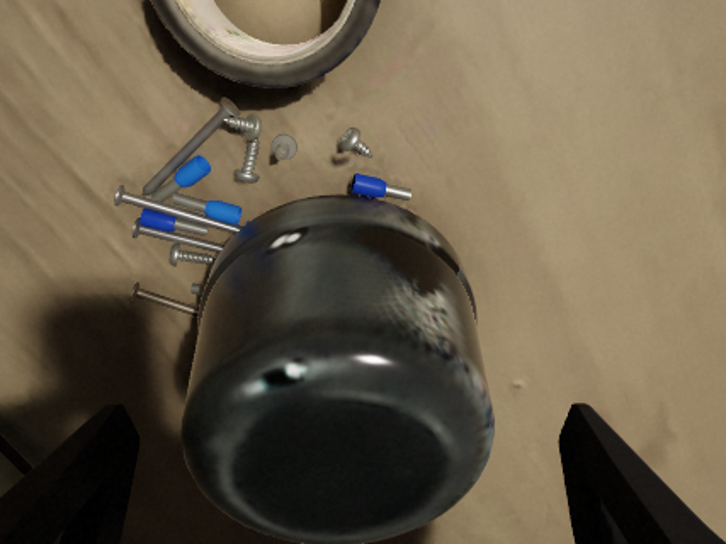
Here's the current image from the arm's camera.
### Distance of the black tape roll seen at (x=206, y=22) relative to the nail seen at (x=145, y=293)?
~3 inches

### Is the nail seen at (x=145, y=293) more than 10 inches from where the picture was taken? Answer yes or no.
no

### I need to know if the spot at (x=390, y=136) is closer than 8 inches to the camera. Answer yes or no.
yes

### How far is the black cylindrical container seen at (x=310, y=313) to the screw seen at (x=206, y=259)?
~2 inches

